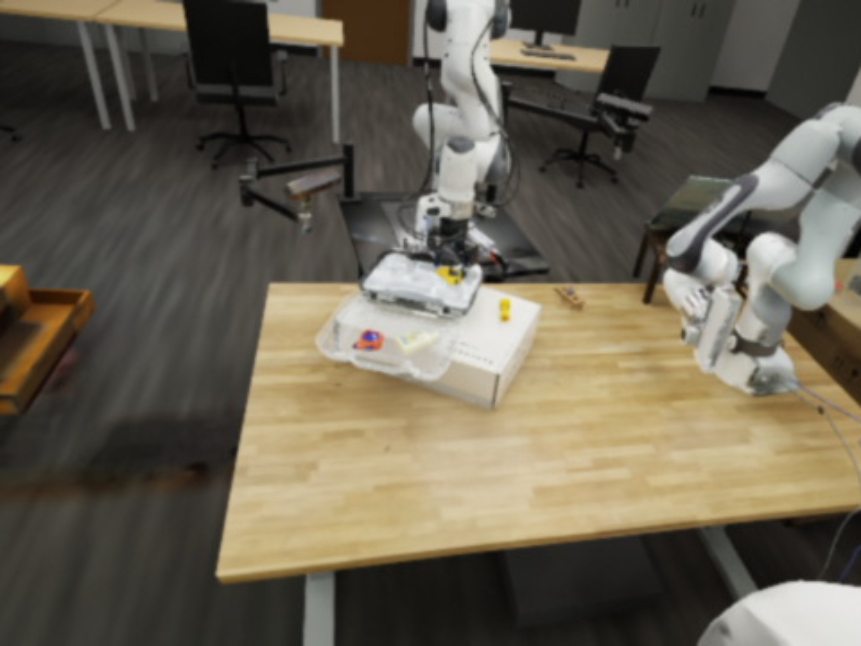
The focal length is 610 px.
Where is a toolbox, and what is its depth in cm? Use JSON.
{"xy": [382, 359], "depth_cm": 126.8}
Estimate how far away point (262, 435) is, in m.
1.252
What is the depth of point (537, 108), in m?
2.079
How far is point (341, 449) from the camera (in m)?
1.251
